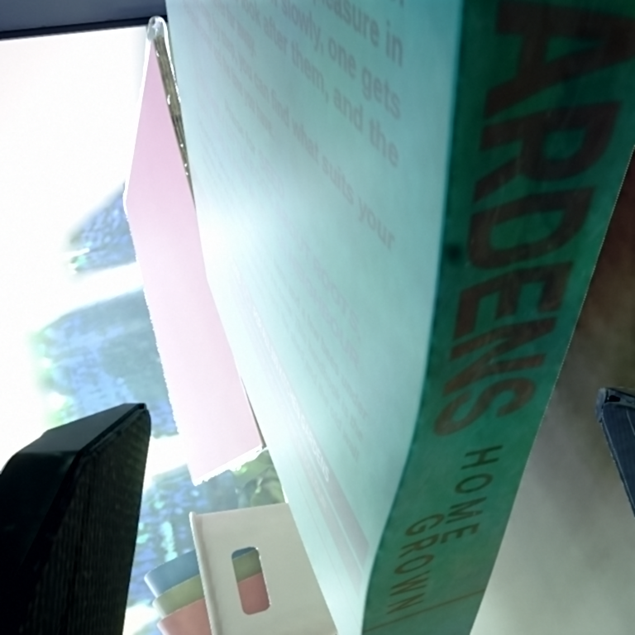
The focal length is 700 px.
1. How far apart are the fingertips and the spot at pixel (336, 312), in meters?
That's about 0.027 meters.
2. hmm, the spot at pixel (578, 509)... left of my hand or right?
Looks like right.
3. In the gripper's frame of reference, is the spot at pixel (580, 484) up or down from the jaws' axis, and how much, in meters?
The gripper should go 0.051 meters down.
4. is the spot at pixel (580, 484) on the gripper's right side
yes
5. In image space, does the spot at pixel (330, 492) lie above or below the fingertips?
The spot at pixel (330, 492) appears below the fingertips in the picture.
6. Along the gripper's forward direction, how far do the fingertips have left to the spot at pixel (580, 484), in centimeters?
The spot at pixel (580, 484): 3.7 centimeters.
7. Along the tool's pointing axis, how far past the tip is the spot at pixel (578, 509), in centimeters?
Close to 3.7 centimeters.
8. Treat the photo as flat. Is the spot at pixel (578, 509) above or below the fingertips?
The spot at pixel (578, 509) appears below the fingertips in the photo.
